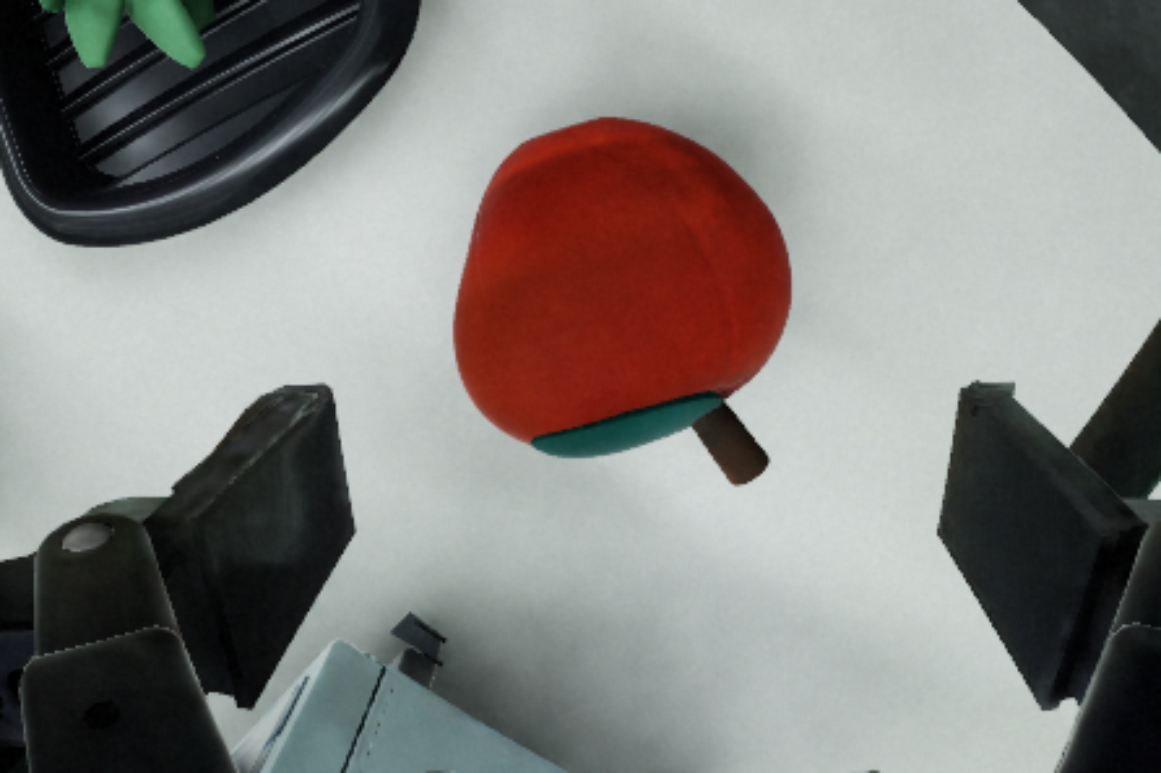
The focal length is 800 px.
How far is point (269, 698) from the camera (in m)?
0.274
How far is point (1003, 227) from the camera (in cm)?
23.0
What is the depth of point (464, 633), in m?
0.263
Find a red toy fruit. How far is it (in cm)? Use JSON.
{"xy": [623, 303], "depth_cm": 15.5}
